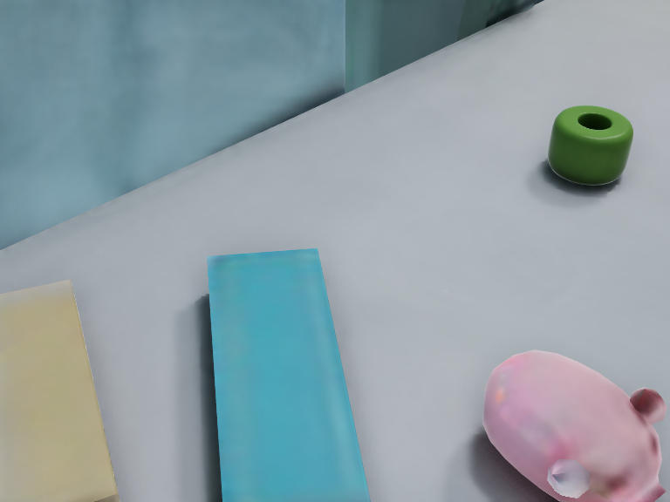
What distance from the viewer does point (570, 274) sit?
0.869ft

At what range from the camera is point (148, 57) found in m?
0.338

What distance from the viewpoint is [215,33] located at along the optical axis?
33.9 centimetres

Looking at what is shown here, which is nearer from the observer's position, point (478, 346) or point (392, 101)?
point (478, 346)

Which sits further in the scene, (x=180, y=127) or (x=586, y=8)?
(x=586, y=8)

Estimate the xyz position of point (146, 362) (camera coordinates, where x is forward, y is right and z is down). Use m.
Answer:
(0.234, -0.052, 0.030)

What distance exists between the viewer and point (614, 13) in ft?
1.408

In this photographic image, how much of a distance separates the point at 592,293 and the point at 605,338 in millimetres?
20

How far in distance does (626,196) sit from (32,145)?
21.1 centimetres

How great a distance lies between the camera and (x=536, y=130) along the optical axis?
0.336 metres

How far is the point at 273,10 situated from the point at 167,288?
0.133 metres

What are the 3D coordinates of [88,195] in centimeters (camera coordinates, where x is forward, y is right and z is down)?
(34.6, -10.0, -2.2)

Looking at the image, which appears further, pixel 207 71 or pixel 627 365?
pixel 207 71

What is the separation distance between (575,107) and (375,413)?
0.150m

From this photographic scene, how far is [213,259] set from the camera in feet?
0.813

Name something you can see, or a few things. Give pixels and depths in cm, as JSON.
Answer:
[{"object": "green bead", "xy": [583, 159], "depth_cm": 29.6}, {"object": "pink pig toy", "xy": [538, 401], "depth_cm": 19.1}, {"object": "teal block", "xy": [293, 454], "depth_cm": 19.2}]

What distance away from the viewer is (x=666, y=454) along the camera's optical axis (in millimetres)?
210

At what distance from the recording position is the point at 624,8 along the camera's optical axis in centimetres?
43.5
